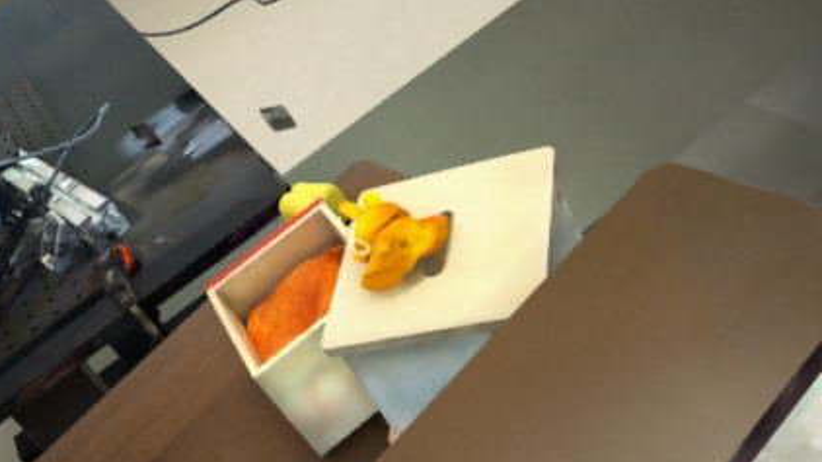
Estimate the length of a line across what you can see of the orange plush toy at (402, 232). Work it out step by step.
True span ≈ 6.7 cm
Endpoints: (351, 249), (447, 218)
Span in the image = √((447 - 351)² + (249 - 218)²) = 101 px
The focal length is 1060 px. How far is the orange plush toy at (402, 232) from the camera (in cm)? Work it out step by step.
Distance from the camera = focal length × true span / span in the image = 1060 × 6.7 / 101 = 70.3 cm
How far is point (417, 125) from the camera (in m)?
2.341
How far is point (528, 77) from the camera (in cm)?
228.9
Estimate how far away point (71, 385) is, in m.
1.059
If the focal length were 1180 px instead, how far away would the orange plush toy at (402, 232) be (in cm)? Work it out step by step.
Distance from the camera = focal length × true span / span in the image = 1180 × 6.7 / 101 = 78.3 cm
